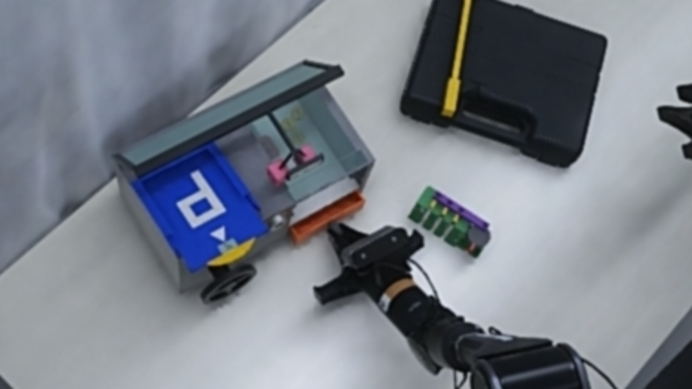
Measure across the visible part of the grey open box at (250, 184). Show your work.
Real span ≈ 30.4 cm
Edges: (146, 237), (357, 132)
Span in pixels = √((357 - 146)² + (237 - 132)²) = 236 px
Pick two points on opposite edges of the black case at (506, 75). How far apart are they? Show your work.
Real span ≈ 26.9 cm
Edges: (417, 46), (593, 105)
Span in pixels = √((593 - 417)² + (105 - 46)²) = 186 px
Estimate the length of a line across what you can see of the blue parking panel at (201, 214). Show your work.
Real span ≈ 9.4 cm
Edges: (172, 230), (240, 195)
Span in pixels = √((240 - 172)² + (230 - 195)²) = 76 px
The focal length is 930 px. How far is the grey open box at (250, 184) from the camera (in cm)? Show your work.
Distance = focal length × real span / span in pixels = 930 × 30.4 / 236 = 119.8 cm
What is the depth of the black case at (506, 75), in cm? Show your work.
Distance = focal length × real span / span in pixels = 930 × 26.9 / 186 = 134.5 cm
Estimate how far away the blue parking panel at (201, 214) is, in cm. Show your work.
Distance = focal length × real span / span in pixels = 930 × 9.4 / 76 = 115.0 cm
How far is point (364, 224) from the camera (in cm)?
130.7
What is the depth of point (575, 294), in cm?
130.7
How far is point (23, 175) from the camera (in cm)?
108.4
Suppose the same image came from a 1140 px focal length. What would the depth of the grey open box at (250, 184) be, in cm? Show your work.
Distance = focal length × real span / span in pixels = 1140 × 30.4 / 236 = 146.8 cm
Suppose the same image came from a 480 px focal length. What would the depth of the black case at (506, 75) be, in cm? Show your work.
Distance = focal length × real span / span in pixels = 480 × 26.9 / 186 = 69.4 cm
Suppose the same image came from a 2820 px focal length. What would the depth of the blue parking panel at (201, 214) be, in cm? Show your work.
Distance = focal length × real span / span in pixels = 2820 × 9.4 / 76 = 348.8 cm
